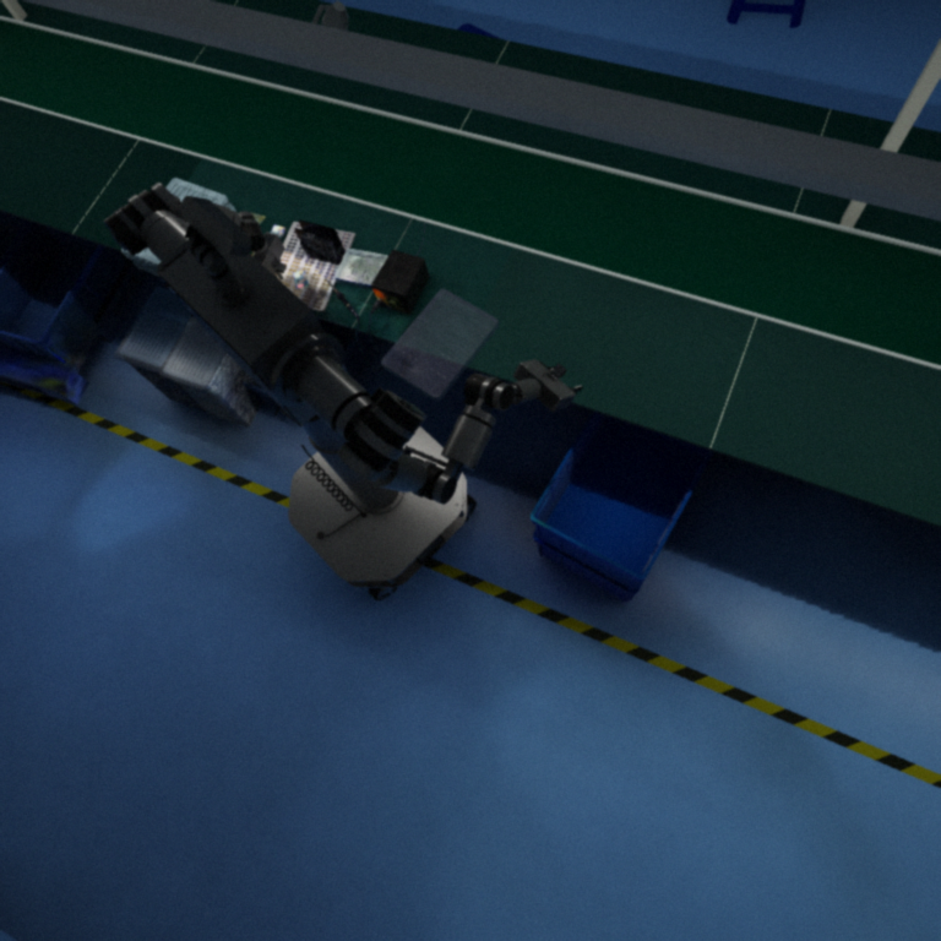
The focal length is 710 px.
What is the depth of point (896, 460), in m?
1.984
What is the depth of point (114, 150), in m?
2.759
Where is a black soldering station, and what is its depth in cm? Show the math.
Position in the image: (400, 281)
Edge pixels: (386, 307), (413, 256)
Size in pixels = √((413 − 386)² + (307 − 256)²) = 58 px
Real size ≈ 18.6 cm
Distance = focal length × real size / size in pixels = 710 × 18.6 / 58 = 227.7 cm
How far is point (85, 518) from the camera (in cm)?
309.5
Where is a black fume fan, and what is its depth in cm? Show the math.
Position in the image: (324, 245)
Edge pixels: (297, 236), (344, 248)
Size in pixels = √((344 − 297)² + (248 − 236)²) = 49 px
Real size ≈ 15.7 cm
Distance = focal length × real size / size in pixels = 710 × 15.7 / 49 = 227.5 cm
